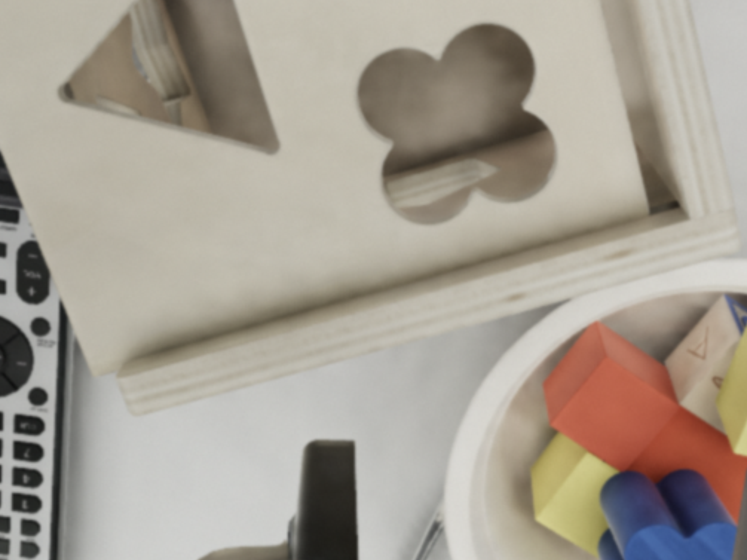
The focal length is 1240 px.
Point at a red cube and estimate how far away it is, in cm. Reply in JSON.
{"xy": [605, 398], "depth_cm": 38.2}
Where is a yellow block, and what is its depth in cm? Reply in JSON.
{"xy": [557, 479], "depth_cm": 39.8}
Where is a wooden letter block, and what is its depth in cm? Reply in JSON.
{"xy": [688, 373], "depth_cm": 39.0}
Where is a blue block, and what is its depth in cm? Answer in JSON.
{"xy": [664, 525], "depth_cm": 35.5}
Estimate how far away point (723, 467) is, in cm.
39.2
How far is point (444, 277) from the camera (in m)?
0.272
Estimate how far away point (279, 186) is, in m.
0.269
